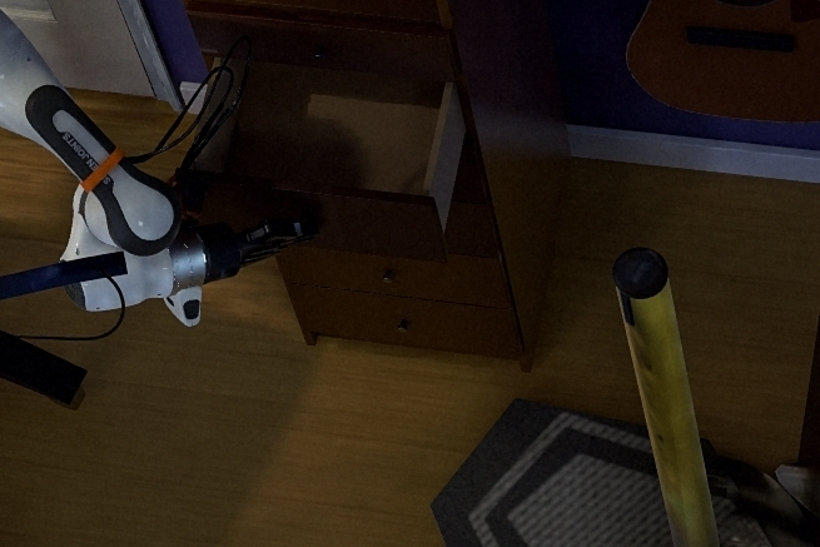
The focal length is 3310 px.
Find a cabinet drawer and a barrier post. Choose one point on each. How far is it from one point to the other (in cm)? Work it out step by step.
Cabinet drawer: at (209, 30), depth: about 440.5 cm
Barrier post: at (695, 506), depth: about 479.5 cm
Offset in the image plane: about 96.1 cm
Depth offset = 479.5 - 440.5 = 39.0 cm
Total distance = sqrt(offset in the image plane^2 + depth offset^2) = sqrt(96.1^2 + 39.0^2) = 103.7 cm
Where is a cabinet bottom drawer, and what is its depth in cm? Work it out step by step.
Pixel: (376, 323)
Opposite edges: (295, 309), (518, 330)
Apparent span = sqrt((518 - 295)^2 + (330 - 309)^2) = 224 px
Actual span: about 35.6 cm
Depth = focal length * actual span / apparent span = 3310 * 35.6 / 224 = 526.1 cm
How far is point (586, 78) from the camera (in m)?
5.213
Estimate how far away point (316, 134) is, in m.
4.581
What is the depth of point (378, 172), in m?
4.541
